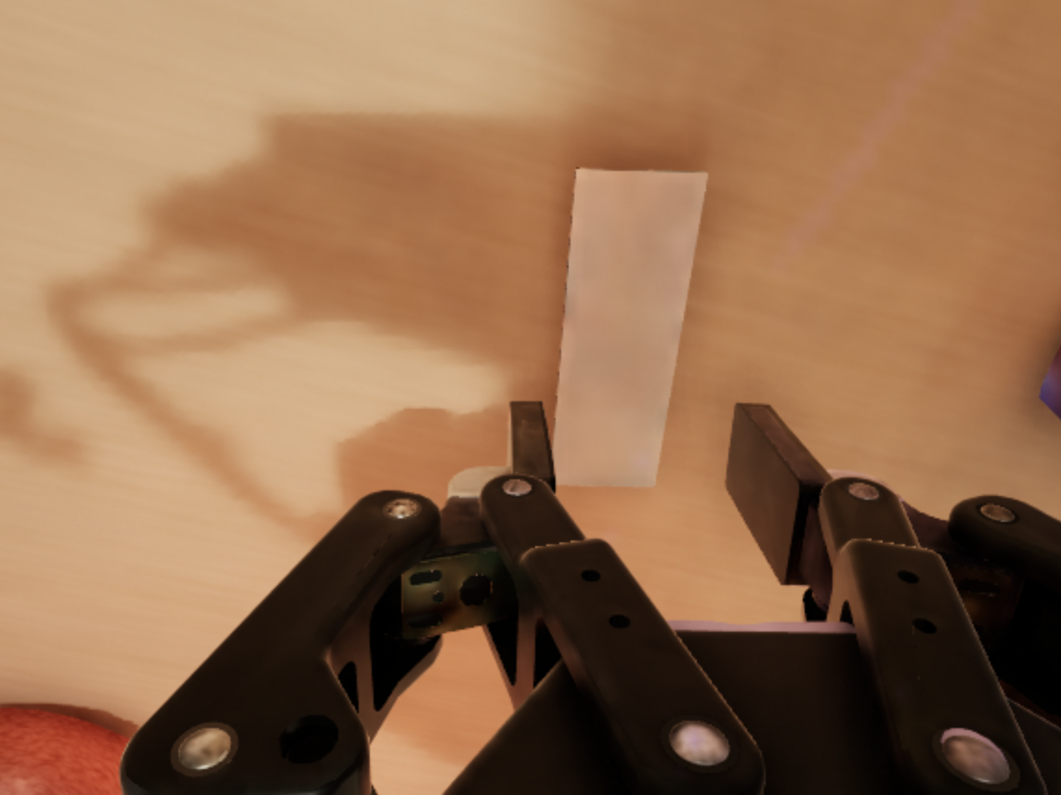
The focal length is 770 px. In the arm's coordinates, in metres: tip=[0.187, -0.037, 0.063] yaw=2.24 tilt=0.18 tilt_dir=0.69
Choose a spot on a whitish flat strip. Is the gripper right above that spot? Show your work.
Whitish flat strip: pixel (601, 409)
Spot straight below the gripper: (623, 397)
Error right in the picture ≈ -0.005 m
Error up in the picture ≈ -0.004 m
Picture right, in the arm's axes = (cos(yaw), sin(yaw)) = (cos(2.24), sin(2.24)) = (-0.620, 0.784)
Picture up, in the arm's axes = (-sin(yaw), cos(yaw)) = (-0.784, -0.620)
Move = error right · picture right + error up · picture up = -0.005 · (-0.620, 0.784) + (-0.004) · (-0.784, -0.620) = (0.006, -0.001) m
Goal = tip + move = (0.187, -0.037) + (0.006, -0.001) = (0.193, -0.038) m
Distance to move = √(0.006² + (-0.001)²) = 0.006 m
Lined up (within 0.02 m)? 0.006 < 0.02, so yes
